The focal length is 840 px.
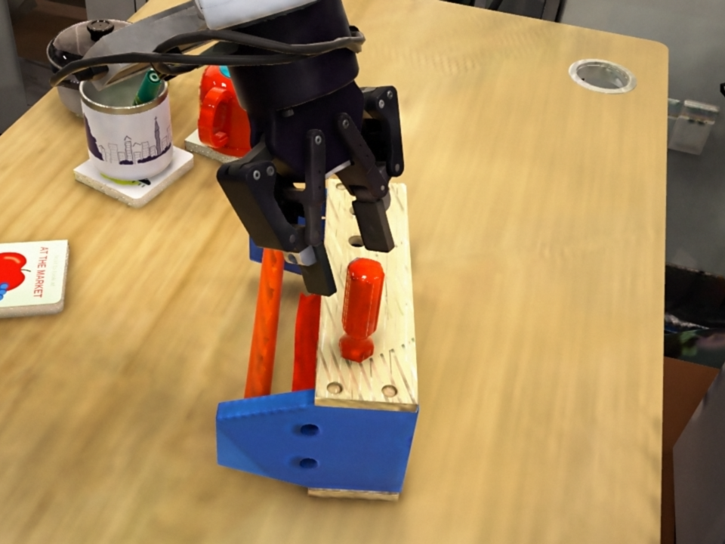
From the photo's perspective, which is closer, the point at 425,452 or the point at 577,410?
the point at 425,452

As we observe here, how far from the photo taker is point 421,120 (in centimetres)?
105.6

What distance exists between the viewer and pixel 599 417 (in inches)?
28.76

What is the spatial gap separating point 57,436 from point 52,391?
0.048m

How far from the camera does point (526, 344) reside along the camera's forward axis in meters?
0.786

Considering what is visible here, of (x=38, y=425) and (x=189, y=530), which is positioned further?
(x=38, y=425)

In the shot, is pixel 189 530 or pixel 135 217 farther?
pixel 135 217

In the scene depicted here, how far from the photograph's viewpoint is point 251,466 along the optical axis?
2.039 ft

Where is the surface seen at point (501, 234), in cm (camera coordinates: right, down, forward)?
(14.7, -4.0, 90.3)

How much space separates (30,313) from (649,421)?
555 millimetres

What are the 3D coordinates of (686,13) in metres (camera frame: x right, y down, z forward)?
(0.618, -0.492, 1.629)

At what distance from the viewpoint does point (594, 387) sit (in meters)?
0.755

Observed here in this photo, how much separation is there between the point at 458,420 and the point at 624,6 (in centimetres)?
120.9

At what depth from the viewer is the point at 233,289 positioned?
2.643 ft

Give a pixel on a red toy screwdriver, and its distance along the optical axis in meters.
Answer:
[367,298], 0.549 meters

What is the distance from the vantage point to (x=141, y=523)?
0.617 m

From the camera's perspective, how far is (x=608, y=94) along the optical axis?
1.142 metres

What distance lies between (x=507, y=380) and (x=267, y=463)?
0.799 feet
